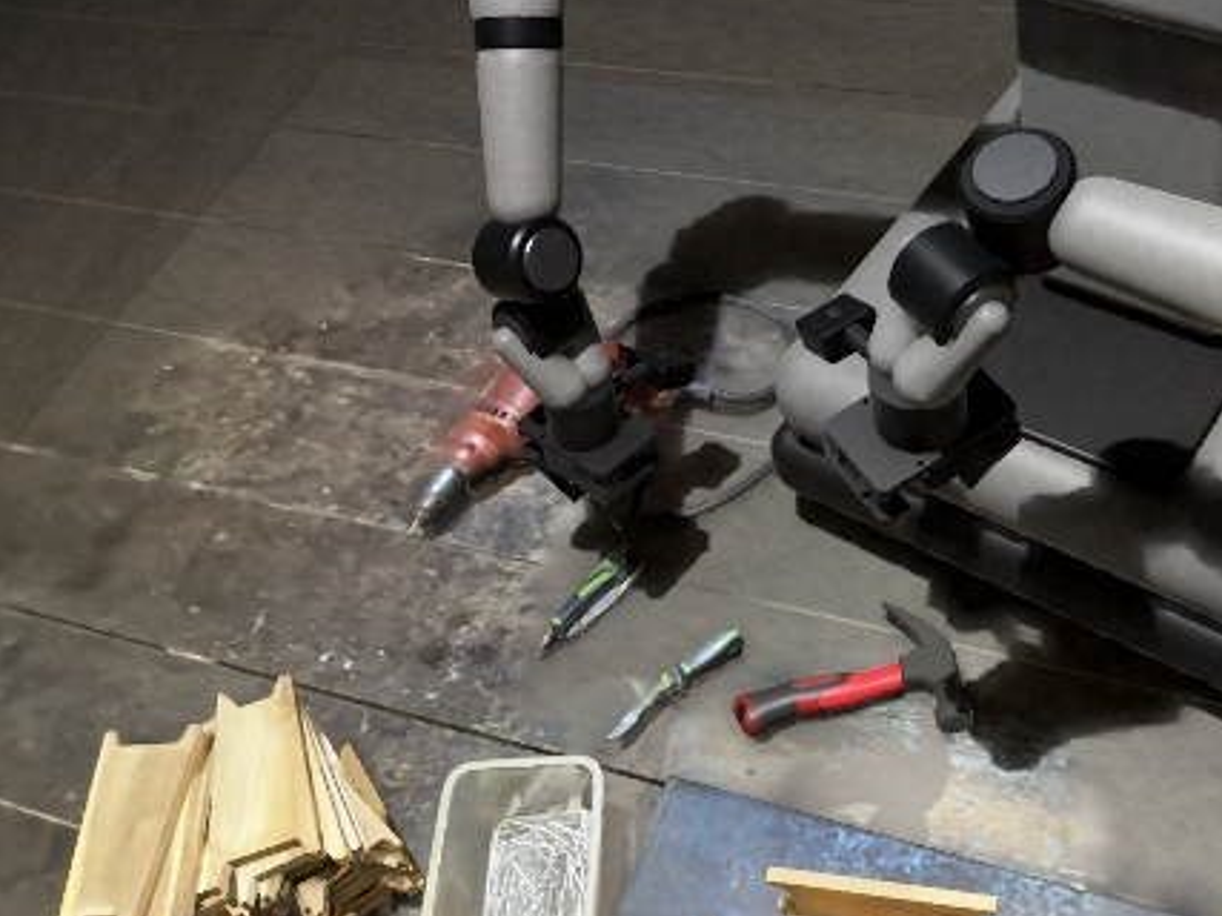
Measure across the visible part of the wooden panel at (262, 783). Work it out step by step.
Physical size ~ 7.5 cm
Opposite edges: (211, 792), (311, 775)
Size in pixels = sqrt((311 - 211)**2 + (792 - 775)**2) = 101 px
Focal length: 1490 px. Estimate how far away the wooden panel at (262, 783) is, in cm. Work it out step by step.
Distance from the camera = focal length * physical size / size in pixels = 1490 * 7.5 / 101 = 110.6 cm
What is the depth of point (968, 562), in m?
1.168
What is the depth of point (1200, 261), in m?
0.736
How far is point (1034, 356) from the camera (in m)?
1.126
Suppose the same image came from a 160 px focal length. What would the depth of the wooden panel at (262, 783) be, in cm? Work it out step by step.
Distance from the camera = focal length * physical size / size in pixels = 160 * 7.5 / 101 = 11.9 cm
